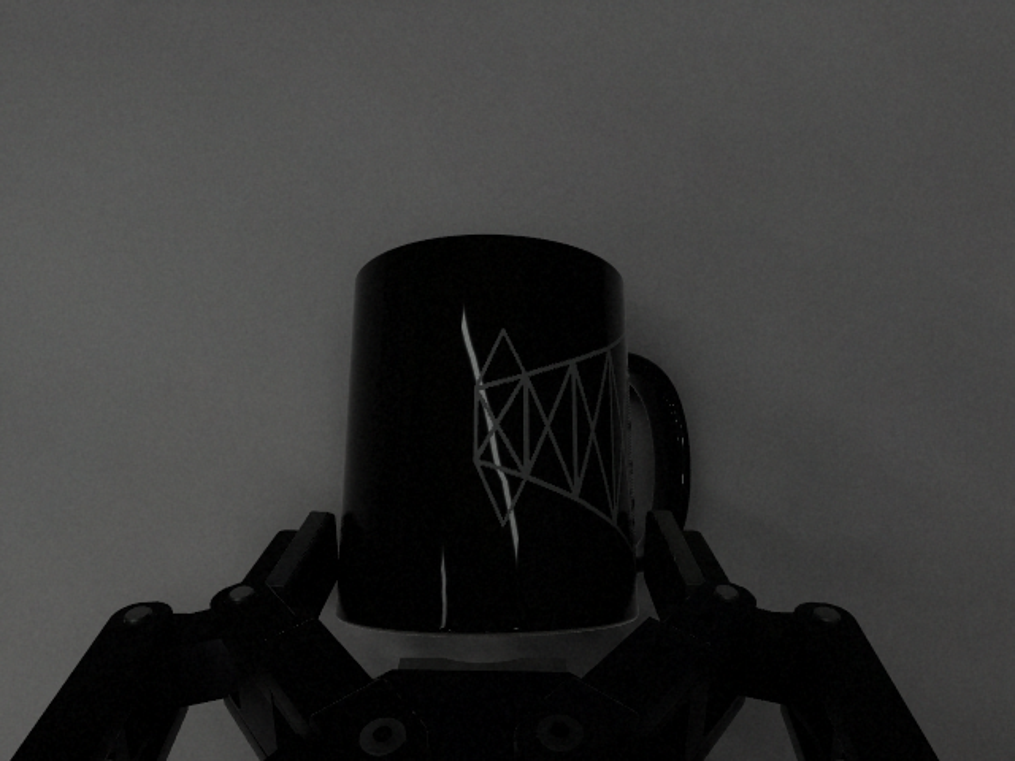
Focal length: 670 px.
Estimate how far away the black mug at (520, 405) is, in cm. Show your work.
True span ≈ 9.5 cm
Edges: (507, 637), (530, 237)
Apparent span = √((530 - 507)² + (637 - 237)²) = 401 px
Distance = focal length × true span / apparent span = 670 × 9.5 / 401 = 15.9 cm
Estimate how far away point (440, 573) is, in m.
0.15
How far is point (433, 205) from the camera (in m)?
0.26
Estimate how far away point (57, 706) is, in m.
0.11
